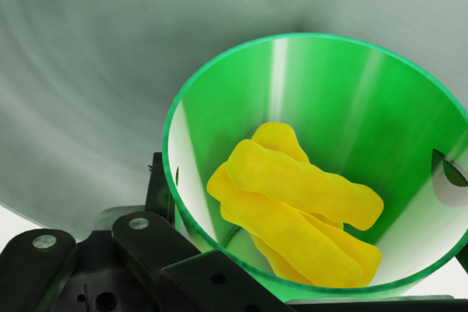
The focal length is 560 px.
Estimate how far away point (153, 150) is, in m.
0.237
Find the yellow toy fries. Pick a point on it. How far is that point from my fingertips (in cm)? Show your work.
Where the fingertips would meet: at (298, 169), depth ≈ 17.1 cm
Yellow toy fries: at (331, 198), depth ≈ 16.8 cm
Ahead = object depth − fingertip depth = 16.8 − 17.1 = -0.3 cm
Right of the fingertips ≈ 0.9 cm
Down from the fingertips ≈ 0.8 cm
Straight-line distance = √(ahead² + right² + down²) = √((-0.3)² + 0.9² + 0.8²) = 1.2 cm
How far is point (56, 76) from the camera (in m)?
0.207
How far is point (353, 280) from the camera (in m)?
0.160
